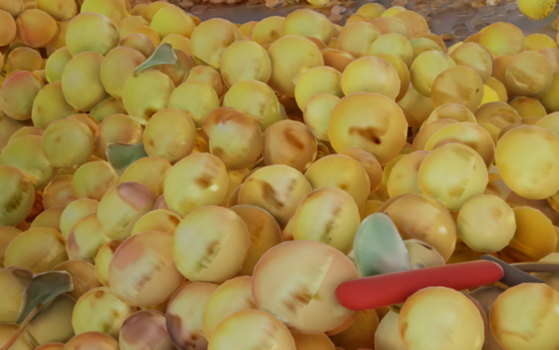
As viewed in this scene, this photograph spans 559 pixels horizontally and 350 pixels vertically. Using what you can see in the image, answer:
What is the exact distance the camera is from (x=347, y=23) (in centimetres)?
141.0

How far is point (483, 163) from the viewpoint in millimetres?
613

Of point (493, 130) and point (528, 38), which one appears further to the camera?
point (528, 38)

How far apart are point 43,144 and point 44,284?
0.466 ft

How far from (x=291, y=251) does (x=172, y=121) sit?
228mm

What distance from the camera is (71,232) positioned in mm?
687

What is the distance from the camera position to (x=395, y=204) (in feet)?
1.935

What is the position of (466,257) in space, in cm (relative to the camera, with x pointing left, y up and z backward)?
(-9.2, -4.1, -61.1)

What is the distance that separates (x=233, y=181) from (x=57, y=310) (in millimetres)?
156

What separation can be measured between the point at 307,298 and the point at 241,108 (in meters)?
0.264

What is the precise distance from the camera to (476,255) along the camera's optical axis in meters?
0.612

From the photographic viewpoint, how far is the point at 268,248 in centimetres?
61.2

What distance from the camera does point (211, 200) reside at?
24.71 inches

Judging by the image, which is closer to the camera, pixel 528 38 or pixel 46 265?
pixel 46 265

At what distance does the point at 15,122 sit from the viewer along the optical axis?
2.854 ft

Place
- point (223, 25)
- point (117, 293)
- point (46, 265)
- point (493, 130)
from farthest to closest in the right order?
1. point (223, 25)
2. point (493, 130)
3. point (46, 265)
4. point (117, 293)

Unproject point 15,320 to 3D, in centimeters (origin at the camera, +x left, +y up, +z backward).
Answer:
(14.0, -7.7, -65.7)

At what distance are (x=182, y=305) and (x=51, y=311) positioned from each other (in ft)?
0.317

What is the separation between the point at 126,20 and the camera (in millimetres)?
1174

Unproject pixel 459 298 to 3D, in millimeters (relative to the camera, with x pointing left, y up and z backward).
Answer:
(-73, -50, -501)

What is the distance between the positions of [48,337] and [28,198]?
0.487ft

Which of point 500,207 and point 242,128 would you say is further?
point 242,128

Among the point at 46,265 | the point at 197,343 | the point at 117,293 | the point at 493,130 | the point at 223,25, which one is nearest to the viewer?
the point at 197,343
